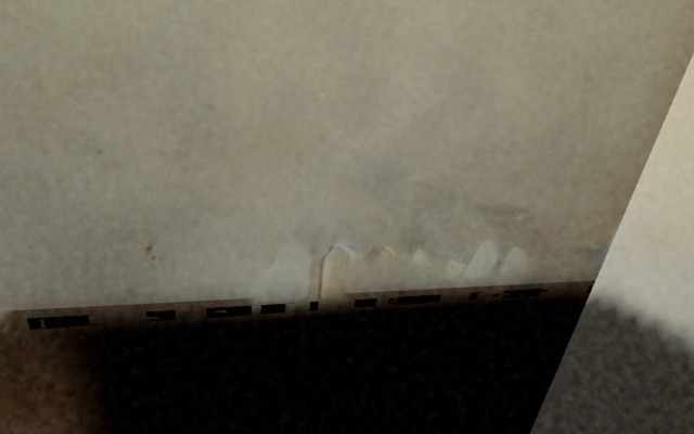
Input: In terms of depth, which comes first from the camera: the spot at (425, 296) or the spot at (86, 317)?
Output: spot at (86, 317)
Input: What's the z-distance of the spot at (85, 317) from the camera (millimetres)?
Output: 515
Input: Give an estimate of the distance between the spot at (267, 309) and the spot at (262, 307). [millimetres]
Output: 11
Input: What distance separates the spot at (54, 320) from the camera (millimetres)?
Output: 504
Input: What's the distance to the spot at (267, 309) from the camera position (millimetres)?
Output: 602
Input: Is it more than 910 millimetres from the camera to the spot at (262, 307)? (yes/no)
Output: No.
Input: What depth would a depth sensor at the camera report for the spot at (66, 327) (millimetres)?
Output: 513
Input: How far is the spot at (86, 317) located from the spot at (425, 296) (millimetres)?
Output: 677
